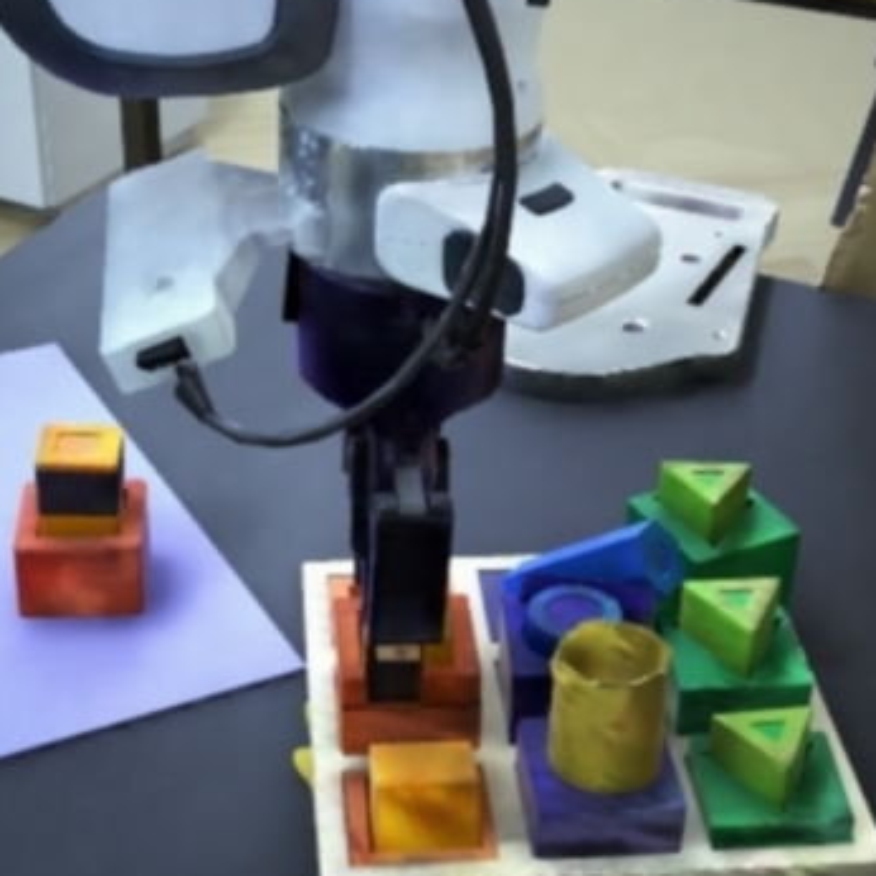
- Whats the length of the golden yellow cylinder located at (603,738)
- About 63 millimeters
- How far from the camera would you say the golden yellow cylinder located at (603,738) is?
- About 688 millimeters
- Grasp planning: width of the yellow-green triangular peg located at (725,502)?
- About 38 millimeters
- Let's figure out how wide the golden yellow cylinder located at (603,738) is.
- About 41 millimeters
- Tell me how far into the scene the red hollow block located at (125,558) sits, measured from the camera.
- About 831 millimeters
